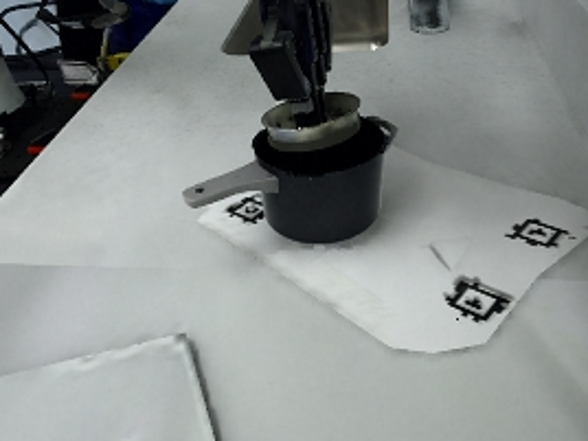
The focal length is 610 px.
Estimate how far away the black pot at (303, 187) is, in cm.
51.2
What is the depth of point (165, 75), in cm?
89.9
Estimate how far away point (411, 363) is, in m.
0.419
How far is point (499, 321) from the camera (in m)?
0.438
